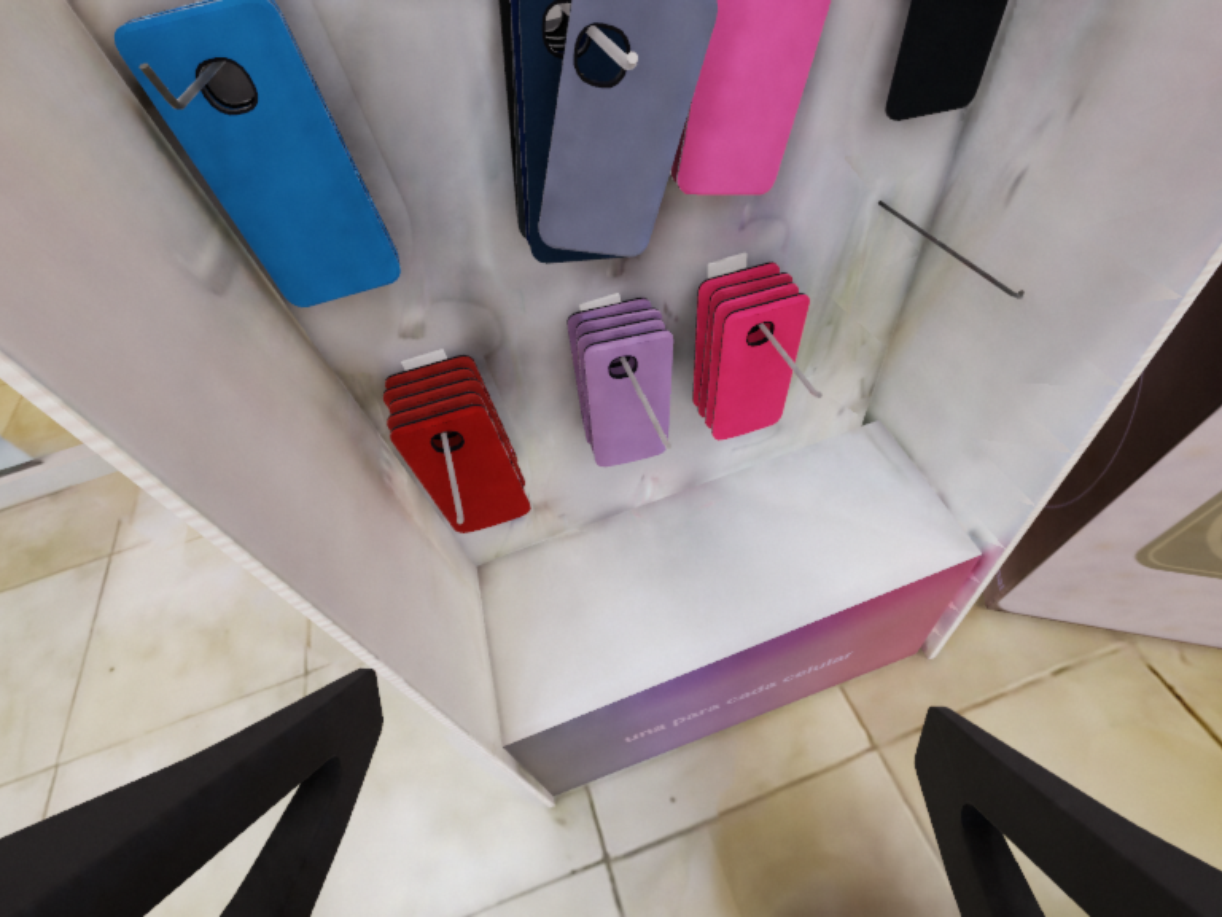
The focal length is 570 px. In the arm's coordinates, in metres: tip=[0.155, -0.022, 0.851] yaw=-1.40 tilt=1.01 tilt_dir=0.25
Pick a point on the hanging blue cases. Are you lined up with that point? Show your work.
Hanging blue cases: pixel (331, 223)
Going straight down, the gripper lands at: (700, 862)
Gap right in the image: about -0.204 m
Gap up in the image: about 0.280 m
Image right, in the arm's axes = (cos(yaw), sin(yaw)) = (cos(-1.40), sin(-1.40)) = (0.170, -0.985)
Image up, in the arm's axes = (-sin(yaw), cos(yaw)) = (0.985, 0.170)
Move = gap right * image right + gap up * image up = -0.204 * (0.170, -0.985) + 0.280 * (0.985, 0.170) = (0.241, 0.249) m
Goal = tip + move = (0.155, -0.022) + (0.241, 0.249) = (0.396, 0.227) m
Distance to move = sqrt(0.241^2 + 0.249^2) = 0.347 m
Lined up (within 0.02 m)? 0.347 >= 0.02, so no
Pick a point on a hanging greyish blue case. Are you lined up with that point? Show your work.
Hanging greyish blue case: pixel (632, 148)
Going straight down, the gripper lands at: (700, 862)
Gap right in the image: about -0.019 m
Gap up in the image: about 0.276 m
Image right, in the arm's axes = (cos(yaw), sin(yaw)) = (cos(-1.40), sin(-1.40)) = (0.170, -0.985)
Image up, in the arm's axes = (-sin(yaw), cos(yaw)) = (0.985, 0.170)
Move = gap right * image right + gap up * image up = -0.019 * (0.170, -0.985) + 0.276 * (0.985, 0.170) = (0.269, 0.066) m
Goal = tip + move = (0.155, -0.022) + (0.269, 0.066) = (0.424, 0.044) m
Distance to move = sqrt(0.269^2 + 0.066^2) = 0.277 m
Lined up (within 0.02 m)? 0.277 >= 0.02, so no
